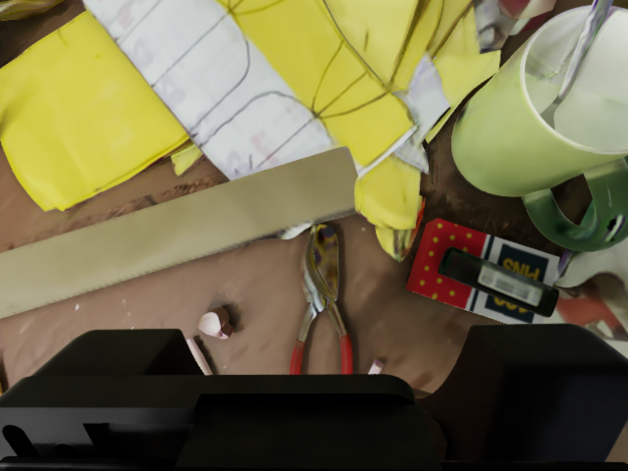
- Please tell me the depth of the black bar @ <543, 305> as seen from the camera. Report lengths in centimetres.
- Maybe 18.6 centimetres.
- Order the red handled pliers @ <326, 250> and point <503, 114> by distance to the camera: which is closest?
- It's point <503, 114>.
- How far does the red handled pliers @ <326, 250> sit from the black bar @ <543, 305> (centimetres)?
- Looks like 15.1 centimetres.
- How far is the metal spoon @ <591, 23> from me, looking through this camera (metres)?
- 0.155 metres or so.
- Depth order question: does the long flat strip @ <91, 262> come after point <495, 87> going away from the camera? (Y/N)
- Y
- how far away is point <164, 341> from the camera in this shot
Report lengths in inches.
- Its depth is about 1.9 inches.
